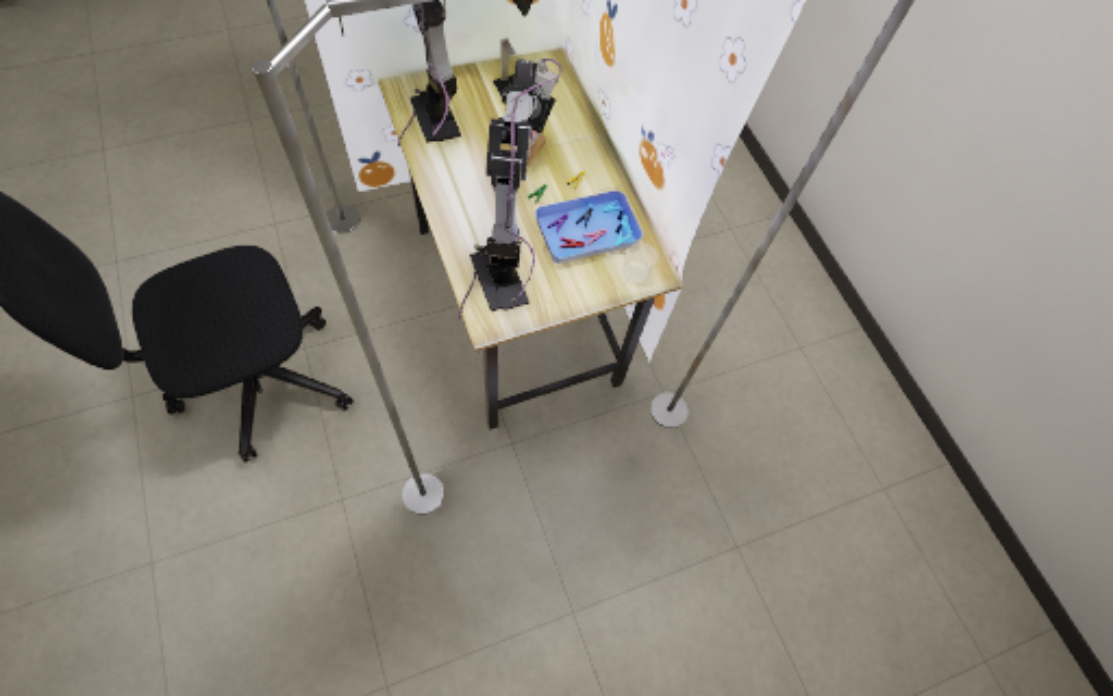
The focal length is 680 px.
Q1. What depth does the camera see the blue tray at? Reply in plain English.
A1. Its depth is about 1.96 m.

Q2. What depth does the camera see the chair at? Reply in plain English.
A2. Its depth is about 2.07 m.

Q3. Can you estimate how long the blue tray is? Reply in plain English.
A3. Estimated 0.27 m.

